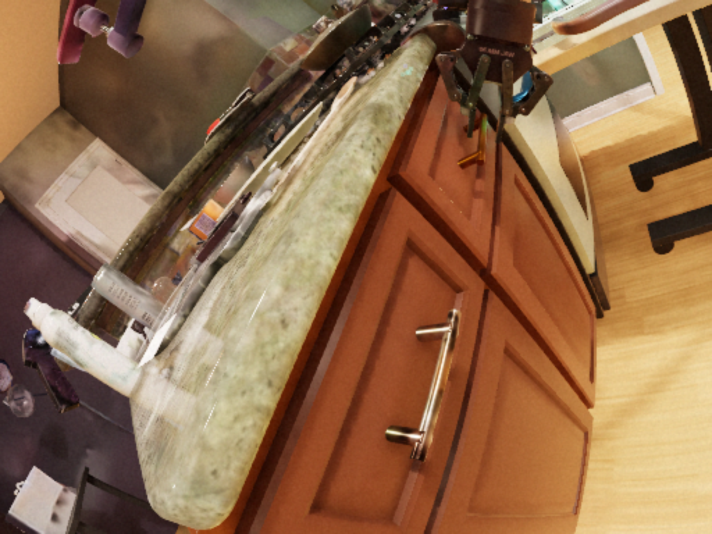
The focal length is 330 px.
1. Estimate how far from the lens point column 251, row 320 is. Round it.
That's 0.15 meters.
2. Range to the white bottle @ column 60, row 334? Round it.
Approximately 0.31 meters.
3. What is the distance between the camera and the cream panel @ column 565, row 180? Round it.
Roughly 0.63 meters.
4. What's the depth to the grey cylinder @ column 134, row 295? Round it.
The camera is 0.49 meters from the grey cylinder @ column 134, row 295.
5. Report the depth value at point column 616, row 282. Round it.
I'd estimate 0.82 meters.
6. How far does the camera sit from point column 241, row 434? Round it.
0.13 meters or so.
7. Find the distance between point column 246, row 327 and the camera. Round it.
0.15 meters, roughly.
